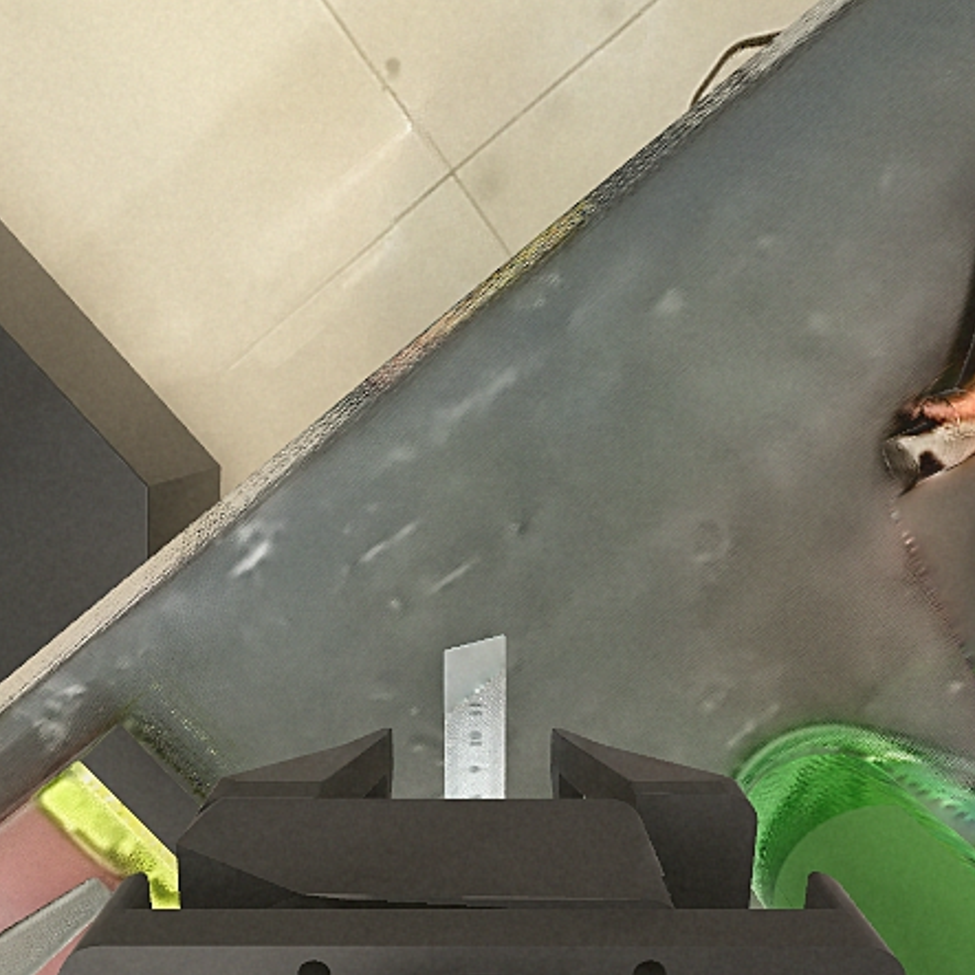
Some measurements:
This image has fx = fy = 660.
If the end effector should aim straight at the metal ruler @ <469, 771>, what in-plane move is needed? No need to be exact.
left 0 cm, then down 2 cm
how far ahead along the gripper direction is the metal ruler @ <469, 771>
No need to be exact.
approx. 2 cm
